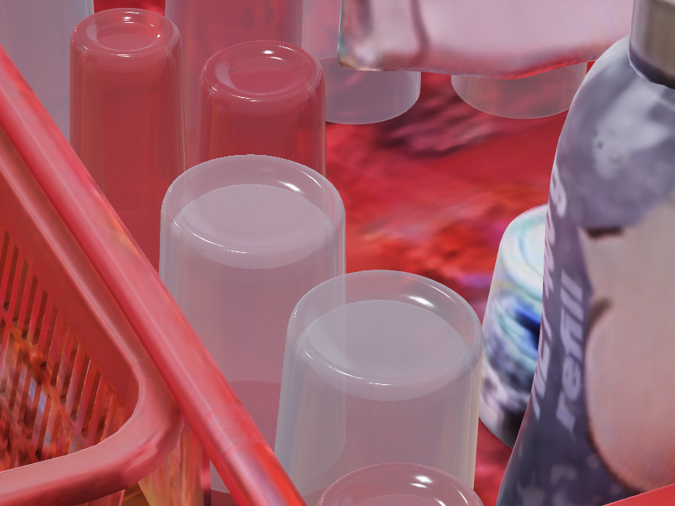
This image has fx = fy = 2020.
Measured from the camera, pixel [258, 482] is 52.3 centimeters away.
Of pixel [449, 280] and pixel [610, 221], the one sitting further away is pixel [449, 280].
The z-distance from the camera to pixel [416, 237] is 80.0 centimeters.
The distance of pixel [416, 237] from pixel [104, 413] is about 22.9 centimeters.
